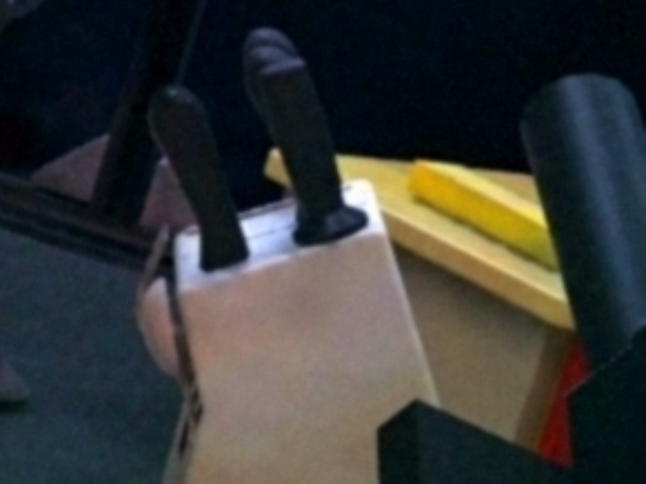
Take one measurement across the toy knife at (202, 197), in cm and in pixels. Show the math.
Real span ≈ 5.7 cm
Opposite edges: (166, 86), (226, 268)
Span in pixels = √((226 - 166)² + (268 - 86)²) = 192 px
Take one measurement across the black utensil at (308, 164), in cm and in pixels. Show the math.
Real span ≈ 5.5 cm
Opposite edges: (275, 64), (334, 241)
Span in pixels = √((334 - 275)² + (241 - 64)²) = 187 px
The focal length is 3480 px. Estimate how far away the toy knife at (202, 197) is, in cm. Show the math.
Distance = focal length · real span / span in pixels = 3480 · 5.7 / 192 = 103.3 cm
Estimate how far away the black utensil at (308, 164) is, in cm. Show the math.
Distance = focal length · real span / span in pixels = 3480 · 5.5 / 187 = 102.4 cm
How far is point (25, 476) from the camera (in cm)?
115.5
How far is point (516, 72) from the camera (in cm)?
145.1
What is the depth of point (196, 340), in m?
1.029
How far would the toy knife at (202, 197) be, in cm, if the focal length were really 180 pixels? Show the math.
Distance = focal length · real span / span in pixels = 180 · 5.7 / 192 = 5.3 cm
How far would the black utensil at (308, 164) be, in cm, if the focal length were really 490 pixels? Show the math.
Distance = focal length · real span / span in pixels = 490 · 5.5 / 187 = 14.4 cm
